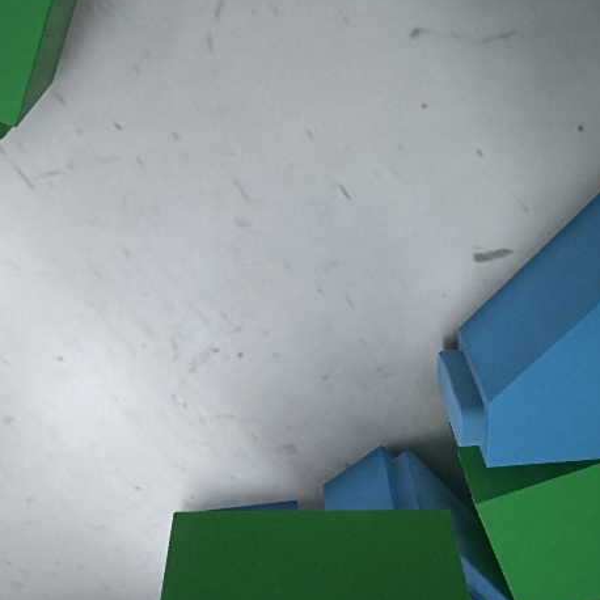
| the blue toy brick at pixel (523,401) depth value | 18.5 centimetres. |
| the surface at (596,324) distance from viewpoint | 17.7 centimetres. |
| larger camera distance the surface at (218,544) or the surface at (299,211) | The surface at (299,211). |
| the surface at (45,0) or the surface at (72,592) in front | The surface at (45,0). |
